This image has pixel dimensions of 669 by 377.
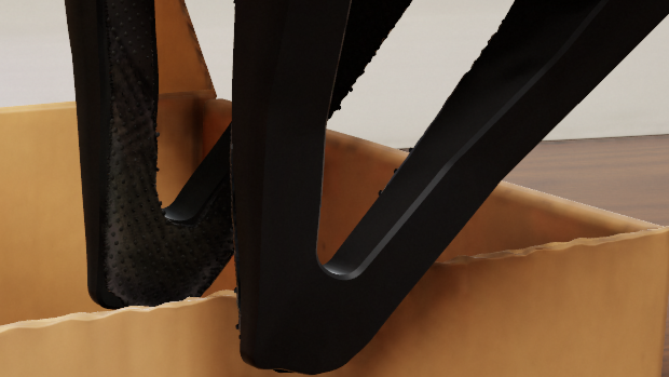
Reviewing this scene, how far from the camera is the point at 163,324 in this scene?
1.021 feet

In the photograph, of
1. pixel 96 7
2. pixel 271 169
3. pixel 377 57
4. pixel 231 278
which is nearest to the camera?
pixel 271 169

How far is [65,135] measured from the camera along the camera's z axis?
455mm

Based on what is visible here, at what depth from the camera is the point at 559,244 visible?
0.352m

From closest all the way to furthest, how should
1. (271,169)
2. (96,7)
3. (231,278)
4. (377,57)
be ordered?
(271,169) < (96,7) < (231,278) < (377,57)

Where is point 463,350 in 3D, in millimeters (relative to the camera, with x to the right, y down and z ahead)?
(19, 24, 345)

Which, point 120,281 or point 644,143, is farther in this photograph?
point 644,143

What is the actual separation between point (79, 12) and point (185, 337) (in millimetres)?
48

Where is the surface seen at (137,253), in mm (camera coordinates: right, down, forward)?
(-28, 9, 329)

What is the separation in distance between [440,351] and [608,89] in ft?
2.026

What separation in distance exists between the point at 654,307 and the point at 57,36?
514mm

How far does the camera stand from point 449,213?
0.306 meters

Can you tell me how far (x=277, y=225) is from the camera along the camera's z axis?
0.292 metres

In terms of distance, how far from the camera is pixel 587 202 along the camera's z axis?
83.9cm

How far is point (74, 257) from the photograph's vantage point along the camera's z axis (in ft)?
1.513

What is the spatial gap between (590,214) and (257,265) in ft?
0.315

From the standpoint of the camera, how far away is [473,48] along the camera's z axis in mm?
921

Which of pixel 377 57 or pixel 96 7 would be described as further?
pixel 377 57

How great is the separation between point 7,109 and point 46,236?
0.027m

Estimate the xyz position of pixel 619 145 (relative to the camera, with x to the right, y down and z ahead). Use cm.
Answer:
(11.4, -1.7, 94.2)

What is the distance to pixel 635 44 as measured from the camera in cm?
30.6

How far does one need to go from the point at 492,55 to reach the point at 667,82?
0.660 m
